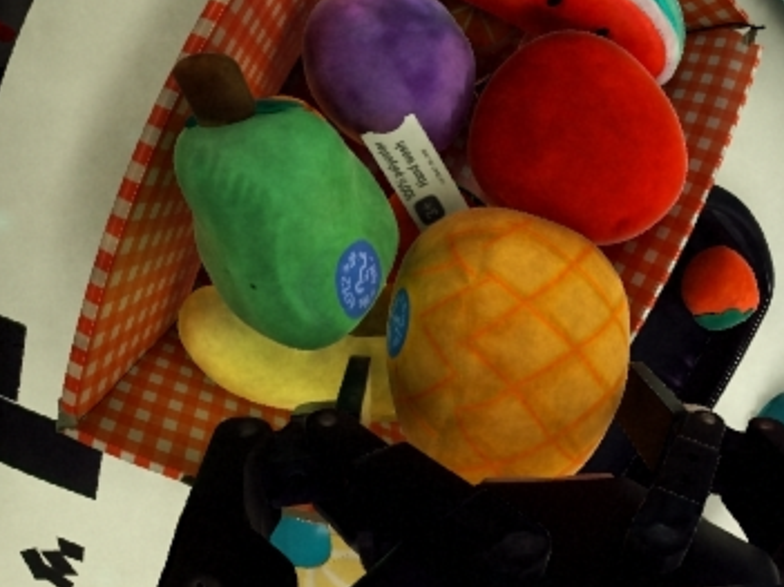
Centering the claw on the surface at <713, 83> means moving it 10 centimetres to the right and 11 centimetres up.
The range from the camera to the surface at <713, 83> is 16 centimetres.
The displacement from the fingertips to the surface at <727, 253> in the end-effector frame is 17 centimetres to the right, 3 centimetres up and 11 centimetres forward.
